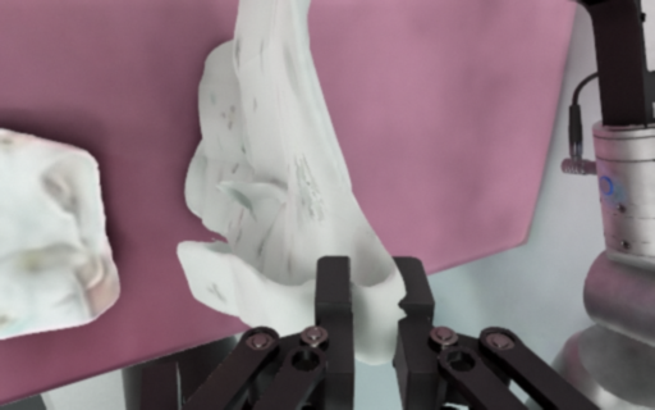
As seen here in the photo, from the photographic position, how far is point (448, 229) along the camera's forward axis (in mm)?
470

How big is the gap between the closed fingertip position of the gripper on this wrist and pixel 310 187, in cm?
3.4

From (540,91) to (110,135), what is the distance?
37.8cm

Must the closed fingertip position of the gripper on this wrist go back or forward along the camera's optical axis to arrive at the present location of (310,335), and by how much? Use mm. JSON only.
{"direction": "back", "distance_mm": 28}

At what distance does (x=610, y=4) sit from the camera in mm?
239

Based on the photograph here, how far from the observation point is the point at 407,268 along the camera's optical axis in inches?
4.26

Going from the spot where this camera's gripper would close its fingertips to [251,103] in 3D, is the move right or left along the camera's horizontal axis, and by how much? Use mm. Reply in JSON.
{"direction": "left", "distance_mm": 43}

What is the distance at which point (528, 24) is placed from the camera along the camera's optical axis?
16.12 inches

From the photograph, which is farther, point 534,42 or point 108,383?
point 108,383

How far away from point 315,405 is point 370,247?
0.129 ft

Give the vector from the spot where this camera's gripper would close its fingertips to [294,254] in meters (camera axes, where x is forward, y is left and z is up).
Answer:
(0.034, 0.021, 0.005)

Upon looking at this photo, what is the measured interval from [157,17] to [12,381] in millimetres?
279

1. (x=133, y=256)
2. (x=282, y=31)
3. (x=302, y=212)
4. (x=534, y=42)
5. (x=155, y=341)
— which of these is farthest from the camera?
(x=534, y=42)

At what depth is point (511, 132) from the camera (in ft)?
1.485

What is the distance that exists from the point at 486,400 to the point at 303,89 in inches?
2.99

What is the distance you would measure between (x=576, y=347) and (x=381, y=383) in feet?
2.352

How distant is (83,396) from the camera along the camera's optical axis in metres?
0.876

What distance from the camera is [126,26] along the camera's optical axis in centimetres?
28.2

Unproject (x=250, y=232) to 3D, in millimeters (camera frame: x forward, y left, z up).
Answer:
(214, 35, -13)

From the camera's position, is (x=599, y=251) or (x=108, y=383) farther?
(x=108, y=383)

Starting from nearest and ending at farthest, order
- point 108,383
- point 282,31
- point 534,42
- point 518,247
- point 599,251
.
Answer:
1. point 282,31
2. point 534,42
3. point 599,251
4. point 518,247
5. point 108,383

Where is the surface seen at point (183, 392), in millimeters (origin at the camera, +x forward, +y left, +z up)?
(552, 169, -221)

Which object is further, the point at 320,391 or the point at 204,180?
the point at 204,180

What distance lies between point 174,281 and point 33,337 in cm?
10.2

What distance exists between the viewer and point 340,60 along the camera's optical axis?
0.349 m

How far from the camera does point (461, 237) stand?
483mm

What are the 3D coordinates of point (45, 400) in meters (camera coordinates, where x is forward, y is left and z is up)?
(0.851, 0.512, -0.354)
